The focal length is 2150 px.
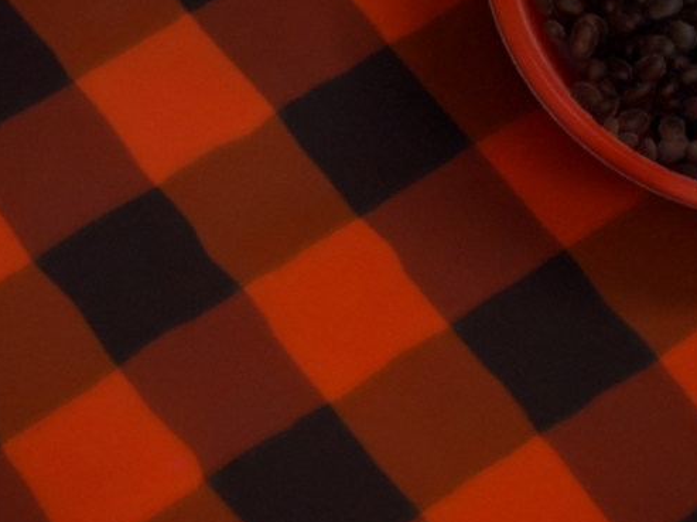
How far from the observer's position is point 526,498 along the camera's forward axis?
595 mm

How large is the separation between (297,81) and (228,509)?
129 millimetres

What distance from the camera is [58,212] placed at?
61.9cm

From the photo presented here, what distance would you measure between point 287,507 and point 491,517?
5.6cm

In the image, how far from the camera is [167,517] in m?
0.592

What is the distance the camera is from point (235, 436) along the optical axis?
1.967 ft

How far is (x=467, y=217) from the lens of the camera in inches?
24.43

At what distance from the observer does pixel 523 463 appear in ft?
1.962

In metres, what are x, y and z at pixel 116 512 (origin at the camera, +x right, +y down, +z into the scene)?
(-0.064, 0.069, 0.592)

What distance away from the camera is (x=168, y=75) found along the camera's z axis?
63.3 centimetres

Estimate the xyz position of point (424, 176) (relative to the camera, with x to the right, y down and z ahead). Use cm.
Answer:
(2.2, -2.5, 62.4)

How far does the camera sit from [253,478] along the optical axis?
596mm

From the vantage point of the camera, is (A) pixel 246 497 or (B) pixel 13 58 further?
(B) pixel 13 58

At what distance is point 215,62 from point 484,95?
8.0 cm

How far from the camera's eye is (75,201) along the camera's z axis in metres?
0.620

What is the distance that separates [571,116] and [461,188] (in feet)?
0.202

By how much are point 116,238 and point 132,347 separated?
33 mm

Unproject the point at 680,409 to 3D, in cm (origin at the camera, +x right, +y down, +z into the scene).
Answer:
(9.3, 4.2, 60.3)

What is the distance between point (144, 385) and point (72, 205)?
58mm

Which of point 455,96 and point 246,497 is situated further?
point 455,96
